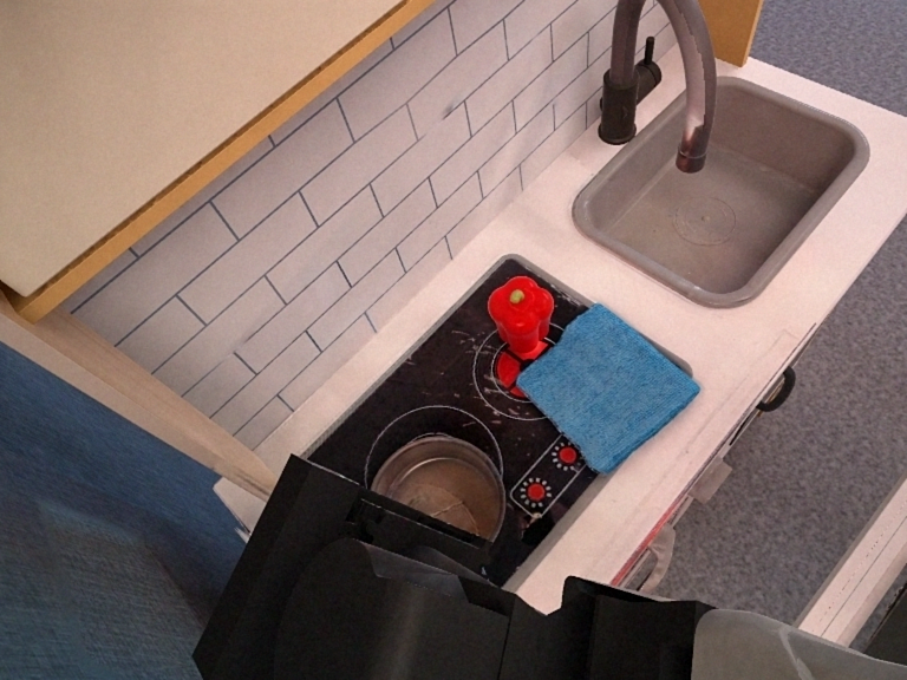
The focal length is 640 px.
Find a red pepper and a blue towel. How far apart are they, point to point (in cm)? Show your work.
Red pepper: pixel (516, 327), depth ~ 48.2 cm
Blue towel: pixel (638, 385), depth ~ 49.3 cm
Offset across the image ~ 10.5 cm
Depth offset = 49.3 - 48.2 = 1.1 cm
Total distance = sqrt(offset across the image**2 + depth offset**2) = sqrt(10.5**2 + 1.1**2) = 10.6 cm
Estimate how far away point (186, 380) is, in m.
0.428
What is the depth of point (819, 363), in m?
1.147
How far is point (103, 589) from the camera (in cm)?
43.3
